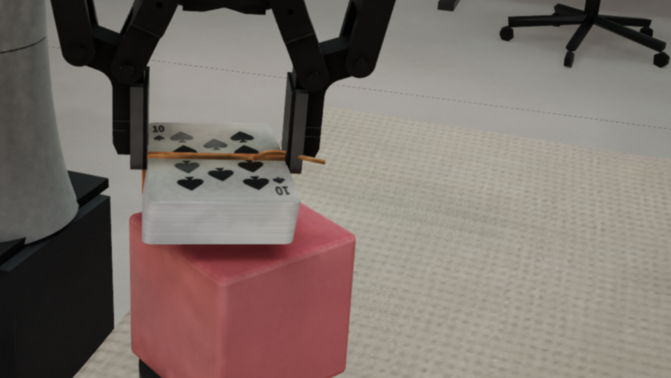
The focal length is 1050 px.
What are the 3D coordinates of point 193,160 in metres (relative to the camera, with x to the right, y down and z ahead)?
(-0.057, -0.011, 0.422)

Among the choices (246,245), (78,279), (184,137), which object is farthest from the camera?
(78,279)

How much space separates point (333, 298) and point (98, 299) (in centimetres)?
47.3

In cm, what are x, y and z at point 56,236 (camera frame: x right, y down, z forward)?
(-20.8, 3.6, 78.1)

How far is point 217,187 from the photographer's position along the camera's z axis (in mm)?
399

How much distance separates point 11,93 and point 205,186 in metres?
0.379

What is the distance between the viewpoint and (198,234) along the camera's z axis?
390mm

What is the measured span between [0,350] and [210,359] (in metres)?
0.403

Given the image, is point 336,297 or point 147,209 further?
point 336,297

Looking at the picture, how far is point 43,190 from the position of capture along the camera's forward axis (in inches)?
30.23

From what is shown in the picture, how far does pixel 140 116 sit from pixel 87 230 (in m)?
0.438

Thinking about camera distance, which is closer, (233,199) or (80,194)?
(233,199)

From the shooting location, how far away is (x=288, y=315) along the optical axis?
1.377 feet

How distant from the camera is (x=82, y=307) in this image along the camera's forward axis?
0.839 metres

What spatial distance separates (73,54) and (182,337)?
12.0 centimetres

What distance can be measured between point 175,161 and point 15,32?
13.70 inches

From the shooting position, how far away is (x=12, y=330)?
2.450 feet

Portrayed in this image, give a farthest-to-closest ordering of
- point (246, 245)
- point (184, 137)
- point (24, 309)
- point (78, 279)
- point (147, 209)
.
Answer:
point (78, 279) → point (24, 309) → point (184, 137) → point (246, 245) → point (147, 209)

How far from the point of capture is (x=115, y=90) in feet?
1.329

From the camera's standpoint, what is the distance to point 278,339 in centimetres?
42.1

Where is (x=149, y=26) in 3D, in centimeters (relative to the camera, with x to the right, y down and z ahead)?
(-6.9, -6.0, 38.5)

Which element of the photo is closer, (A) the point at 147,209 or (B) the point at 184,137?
(A) the point at 147,209

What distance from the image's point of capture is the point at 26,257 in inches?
29.39
